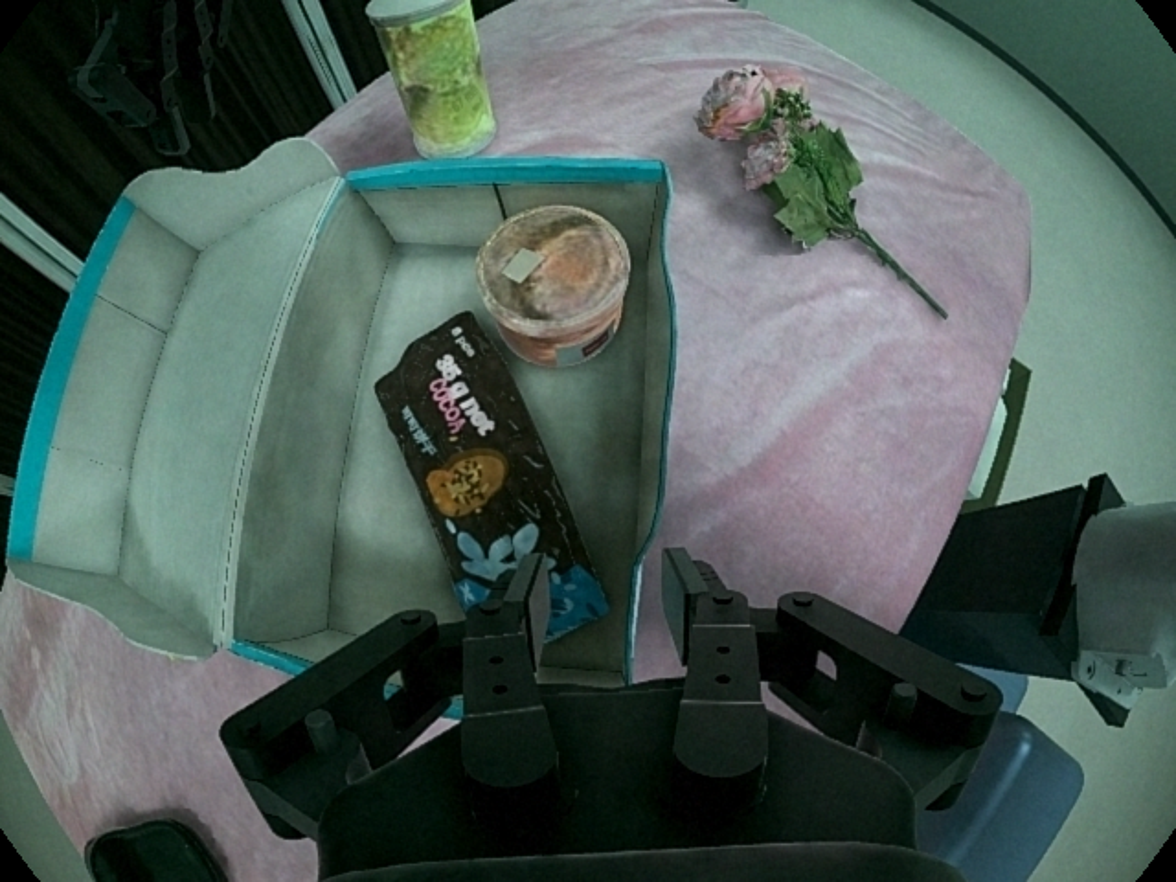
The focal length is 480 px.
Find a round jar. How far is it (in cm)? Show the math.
Position in the image: (566, 348)
Opposite edges: (507, 344), (615, 330)
Apparent size = √((615 − 507)² + (344 − 330)²) = 109 px
True size ≈ 6.7 cm
Depth = focal length × true size / apparent size = 480 × 6.7 / 109 = 29.5 cm
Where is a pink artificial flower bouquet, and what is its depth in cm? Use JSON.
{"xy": [734, 107], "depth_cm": 26.7}
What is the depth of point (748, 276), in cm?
32.8
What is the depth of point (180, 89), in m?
0.17
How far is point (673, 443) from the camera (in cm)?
29.7
